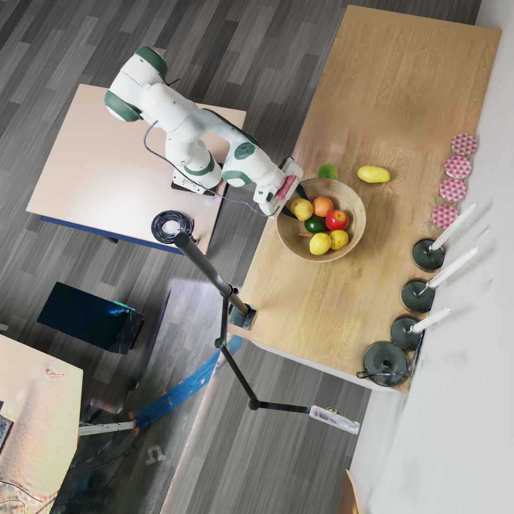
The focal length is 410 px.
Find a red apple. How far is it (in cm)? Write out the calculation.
Pixel: (337, 221)
Edges: (325, 221), (348, 219)
Size in the image = √((348 − 325)² + (221 − 219)²) = 23 px
True size ≈ 8.1 cm
Depth = focal length × true size / size in the image = 410 × 8.1 / 23 = 144.4 cm
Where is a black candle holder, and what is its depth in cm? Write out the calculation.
Pixel: (420, 302)
Edges: (402, 288), (433, 299)
Size in the image = √((433 − 402)² + (299 − 288)²) = 33 px
True size ≈ 10.9 cm
Depth = focal length × true size / size in the image = 410 × 10.9 / 33 = 135.4 cm
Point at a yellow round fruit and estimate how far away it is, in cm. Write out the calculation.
Pixel: (301, 206)
Edges: (294, 201), (310, 217)
Size in the image = √((310 − 294)² + (217 − 201)²) = 23 px
True size ≈ 8.0 cm
Depth = focal length × true size / size in the image = 410 × 8.0 / 23 = 142.6 cm
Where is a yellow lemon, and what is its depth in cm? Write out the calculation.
Pixel: (323, 241)
Edges: (320, 232), (320, 254)
Size in the image = 254 − 232 = 22 px
True size ≈ 7.5 cm
Depth = focal length × true size / size in the image = 410 × 7.5 / 22 = 139.8 cm
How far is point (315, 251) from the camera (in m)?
1.394
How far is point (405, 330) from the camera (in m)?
1.383
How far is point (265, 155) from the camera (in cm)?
126.4
